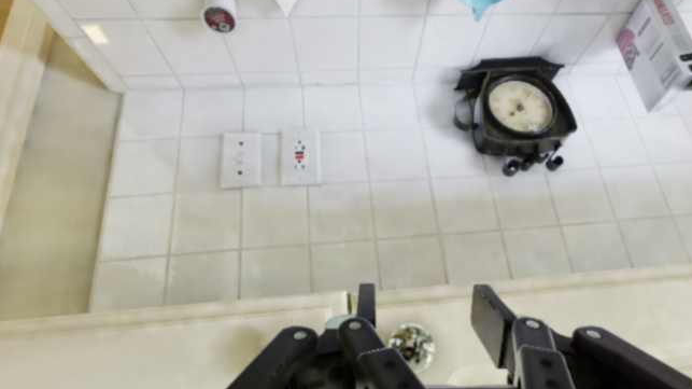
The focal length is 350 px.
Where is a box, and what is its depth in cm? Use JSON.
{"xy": [673, 61], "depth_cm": 54.9}
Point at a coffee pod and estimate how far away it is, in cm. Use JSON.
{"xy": [217, 19], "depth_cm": 50.0}
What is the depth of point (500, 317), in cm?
13.5
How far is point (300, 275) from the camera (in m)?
0.57
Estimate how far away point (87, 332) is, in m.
0.23
